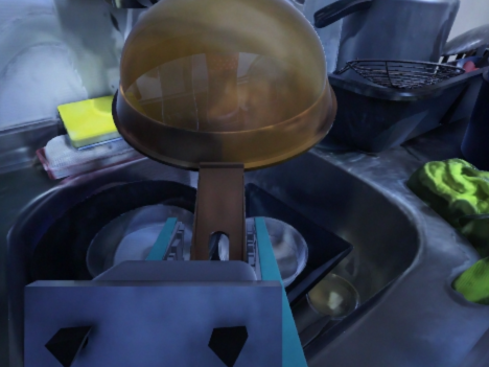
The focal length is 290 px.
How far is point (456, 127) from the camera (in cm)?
53.5
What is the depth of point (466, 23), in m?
1.375
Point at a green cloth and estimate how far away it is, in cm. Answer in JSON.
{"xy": [456, 183], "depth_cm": 33.4}
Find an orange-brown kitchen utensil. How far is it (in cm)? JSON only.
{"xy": [242, 88], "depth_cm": 16.9}
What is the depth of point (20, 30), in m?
0.362
